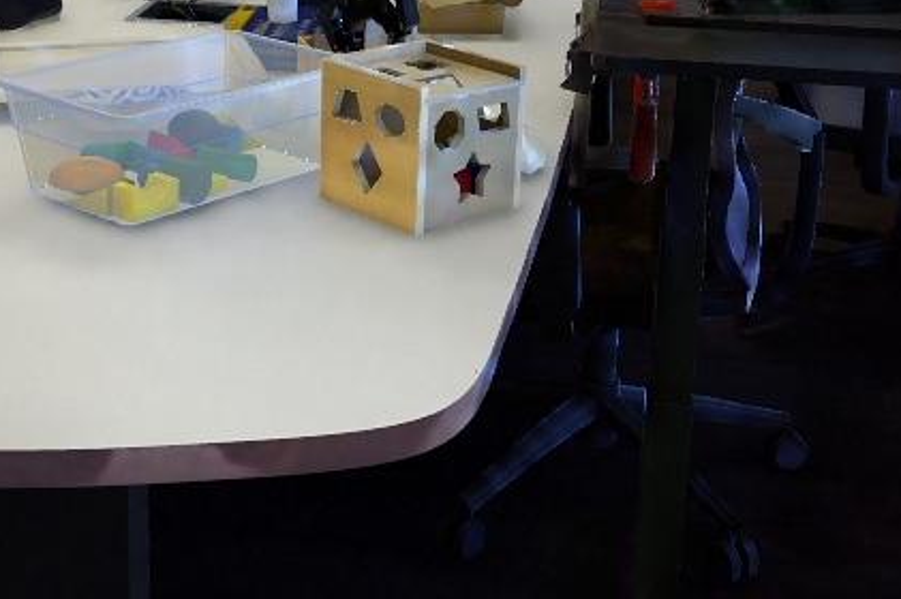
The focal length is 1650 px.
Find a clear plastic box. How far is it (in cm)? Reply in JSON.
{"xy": [146, 163], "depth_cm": 152.1}
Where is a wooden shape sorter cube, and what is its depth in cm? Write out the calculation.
Position in the image: (360, 159)
Opposite edges: (321, 134), (522, 139)
Size in pixels = √((522 − 321)² + (139 − 134)²) = 201 px
True size ≈ 19.4 cm
Depth = focal length × true size / size in pixels = 1650 × 19.4 / 201 = 159.3 cm
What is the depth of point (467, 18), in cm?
232.8
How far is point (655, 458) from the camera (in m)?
1.961
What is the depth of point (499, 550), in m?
2.434
